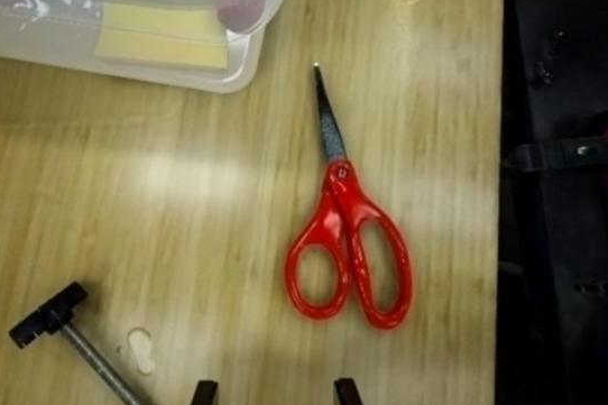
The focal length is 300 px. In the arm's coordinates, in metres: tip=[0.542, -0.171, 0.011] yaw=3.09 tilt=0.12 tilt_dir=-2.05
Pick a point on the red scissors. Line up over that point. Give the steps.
Red scissors: at (339, 196)
Going straight down, the gripper lands at: (270, 333)
Gap right in the image ≈ 0.039 m
Gap up in the image ≈ 0.078 m
Image right, in the arm's axes = (cos(yaw), sin(yaw)) = (cos(3.09), sin(3.09)) = (-0.999, 0.052)
Image up, in the arm's axes = (-sin(yaw), cos(yaw)) = (-0.052, -0.999)
Move = gap right × image right + gap up × image up = 0.039 × (-0.999, 0.052) + 0.078 × (-0.052, -0.999) = (-0.043, -0.076) m
Goal = tip + move = (0.542, -0.171) + (-0.043, -0.076) = (0.499, -0.247) m
Distance to move = √((-0.043)² + (-0.076)²) = 0.087 m
Already lined up (within 0.02 m)? 0.087 ≥ 0.02, so no
